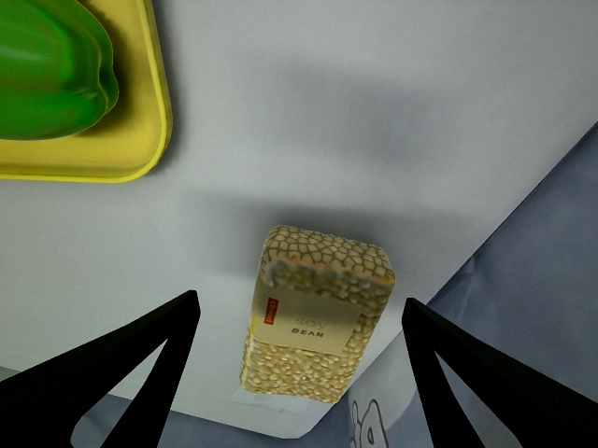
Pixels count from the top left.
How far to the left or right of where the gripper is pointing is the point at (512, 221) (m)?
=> Close to 0.151 m right.
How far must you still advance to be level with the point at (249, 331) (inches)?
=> Something like 2.0 in.
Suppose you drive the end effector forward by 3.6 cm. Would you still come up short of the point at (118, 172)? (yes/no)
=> yes
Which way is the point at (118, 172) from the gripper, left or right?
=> The point at (118, 172)? left.
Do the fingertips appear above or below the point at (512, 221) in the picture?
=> The fingertips appear below the point at (512, 221) in the picture.
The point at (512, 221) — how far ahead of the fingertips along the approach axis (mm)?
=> About 89 mm along the axis.
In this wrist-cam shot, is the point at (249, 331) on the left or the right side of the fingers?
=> That's left.
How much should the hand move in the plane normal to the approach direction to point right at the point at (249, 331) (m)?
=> Move 0.039 m left and 0.076 m down.
